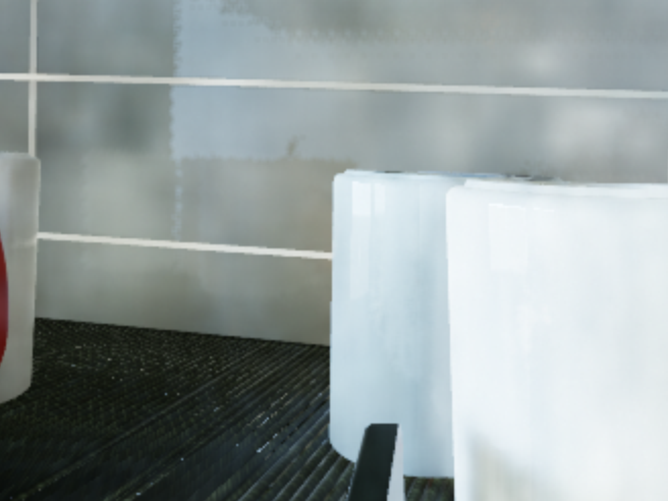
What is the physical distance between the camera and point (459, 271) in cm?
15.5

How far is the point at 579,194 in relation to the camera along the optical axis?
13.2cm

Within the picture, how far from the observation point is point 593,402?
12.9 cm

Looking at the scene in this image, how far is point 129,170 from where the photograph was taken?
1.717 ft

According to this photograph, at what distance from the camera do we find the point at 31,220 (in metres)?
0.376

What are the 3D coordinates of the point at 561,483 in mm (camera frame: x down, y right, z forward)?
(41, 40, 134)

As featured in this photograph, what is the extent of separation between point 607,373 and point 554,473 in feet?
0.068

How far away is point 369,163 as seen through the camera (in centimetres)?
46.8

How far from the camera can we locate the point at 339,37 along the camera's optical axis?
1.535ft

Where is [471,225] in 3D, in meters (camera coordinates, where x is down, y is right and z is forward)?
(-0.005, 0.027, 0.148)

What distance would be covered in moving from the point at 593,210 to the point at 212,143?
39.7 centimetres

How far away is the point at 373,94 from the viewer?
0.463m

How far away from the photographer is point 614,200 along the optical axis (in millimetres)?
126

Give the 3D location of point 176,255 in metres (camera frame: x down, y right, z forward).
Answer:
(0.002, -0.096, 0.517)
